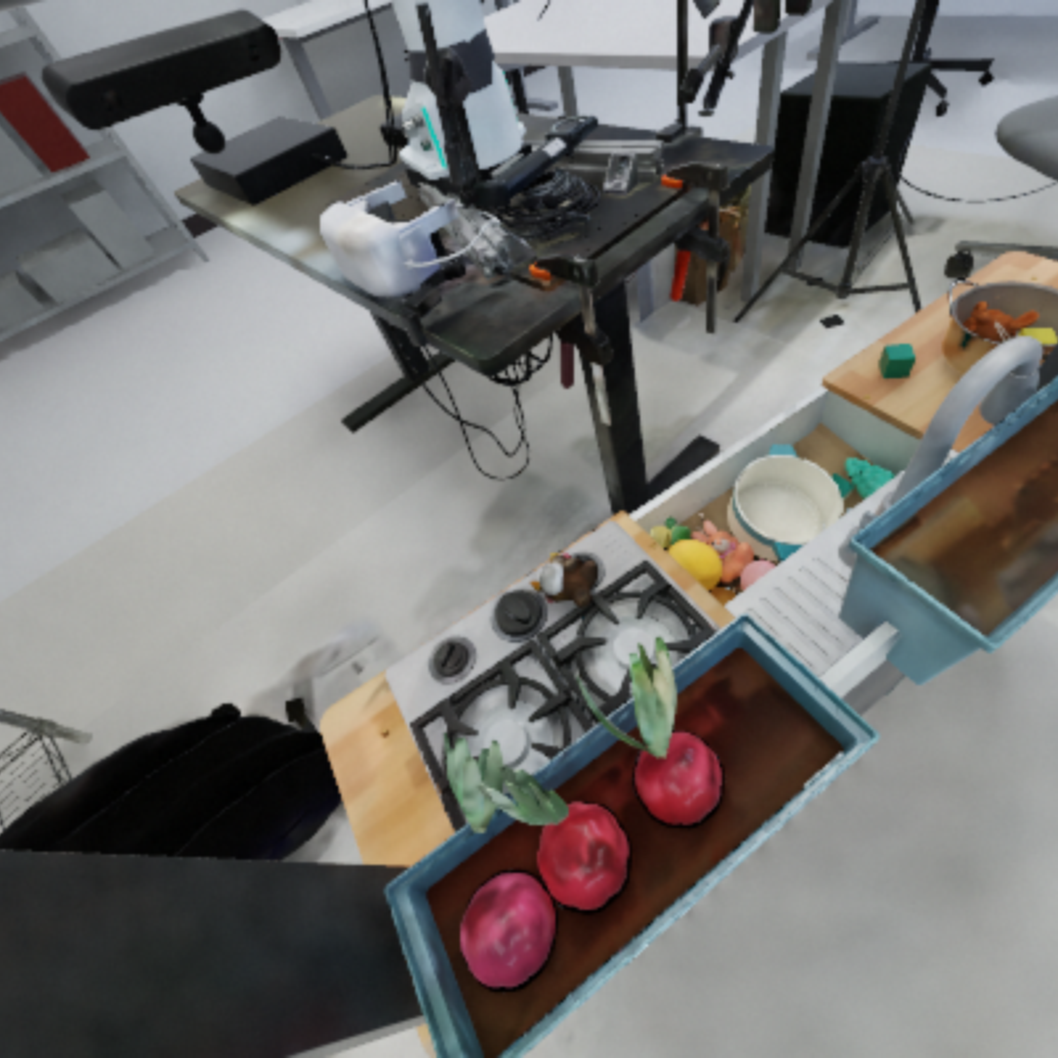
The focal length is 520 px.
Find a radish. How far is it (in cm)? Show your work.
Location: (519, 919)
Edge pixels: (460, 929), (554, 929)
Span in pixels = 554 - 460 = 94 px
Real span ≈ 4.8 cm
Depth = focal length · real span / span in pixels = 520 · 4.8 / 94 = 26.6 cm
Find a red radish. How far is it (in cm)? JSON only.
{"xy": [575, 855], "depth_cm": 27.0}
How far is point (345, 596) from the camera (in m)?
1.33
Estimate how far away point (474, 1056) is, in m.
0.24
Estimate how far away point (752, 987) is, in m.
0.77
